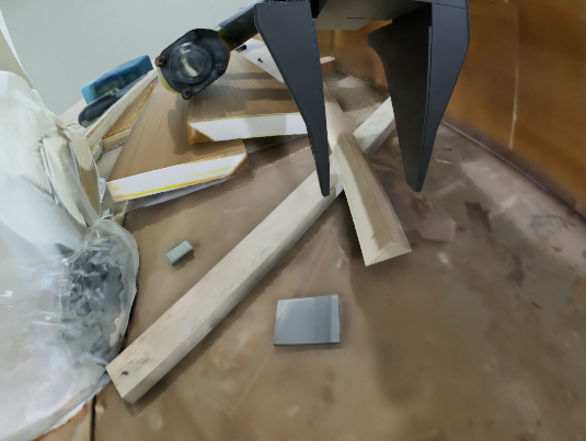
How far is it from point x=134, y=361 over to point x=305, y=111, in centimeters? Digits only. 12.7
Estimate depth: point x=160, y=321. (Unit: centimeters) Digits only. 12.6
Can you tell if point x=305, y=111 is closer to the camera than the wide brown board located at x=154, y=140? Yes
